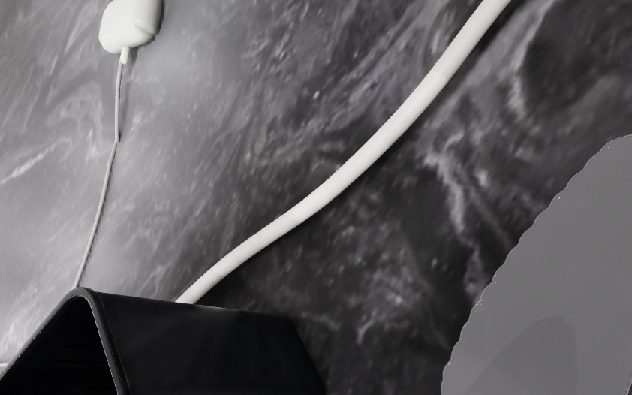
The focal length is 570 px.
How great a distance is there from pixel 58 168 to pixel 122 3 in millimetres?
147

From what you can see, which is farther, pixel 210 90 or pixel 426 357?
pixel 210 90

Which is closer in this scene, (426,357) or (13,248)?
(426,357)

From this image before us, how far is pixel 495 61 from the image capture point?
250 millimetres

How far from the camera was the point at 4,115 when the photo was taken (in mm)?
566

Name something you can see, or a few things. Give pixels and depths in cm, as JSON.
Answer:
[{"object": "white power cord", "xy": [374, 149], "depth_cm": 24.7}, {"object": "grey serving utensil", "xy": [531, 336], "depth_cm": 21.1}, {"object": "white rounded case", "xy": [125, 20], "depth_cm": 41.4}]

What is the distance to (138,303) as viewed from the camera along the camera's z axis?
0.21 meters

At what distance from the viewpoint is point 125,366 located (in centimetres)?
18.3

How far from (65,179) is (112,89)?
0.272 ft

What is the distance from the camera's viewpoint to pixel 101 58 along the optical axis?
1.537 feet

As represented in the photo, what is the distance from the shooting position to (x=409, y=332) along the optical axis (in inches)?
9.56

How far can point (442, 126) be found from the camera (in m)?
0.26

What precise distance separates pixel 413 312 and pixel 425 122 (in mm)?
86

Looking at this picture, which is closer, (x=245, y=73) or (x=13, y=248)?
(x=245, y=73)

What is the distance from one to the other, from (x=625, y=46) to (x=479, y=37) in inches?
2.07

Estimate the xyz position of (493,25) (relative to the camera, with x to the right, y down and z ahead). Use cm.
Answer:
(7.8, -7.5, 25.5)

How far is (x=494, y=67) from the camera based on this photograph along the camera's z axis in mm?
250

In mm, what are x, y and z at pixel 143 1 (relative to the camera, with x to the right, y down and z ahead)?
(-125, -142, 411)
